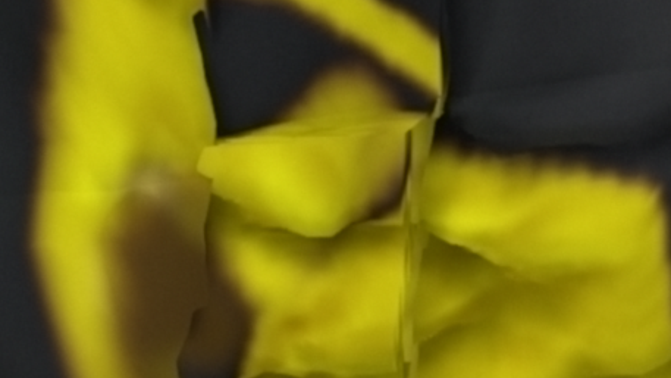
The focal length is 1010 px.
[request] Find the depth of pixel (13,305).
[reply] approximately 2.9 inches
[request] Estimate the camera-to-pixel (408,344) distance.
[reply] approximately 3.2 inches
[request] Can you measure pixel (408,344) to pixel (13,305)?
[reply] approximately 1.2 inches
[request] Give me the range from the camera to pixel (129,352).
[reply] approximately 3.0 inches
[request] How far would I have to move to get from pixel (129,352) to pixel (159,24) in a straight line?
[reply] approximately 1.0 inches
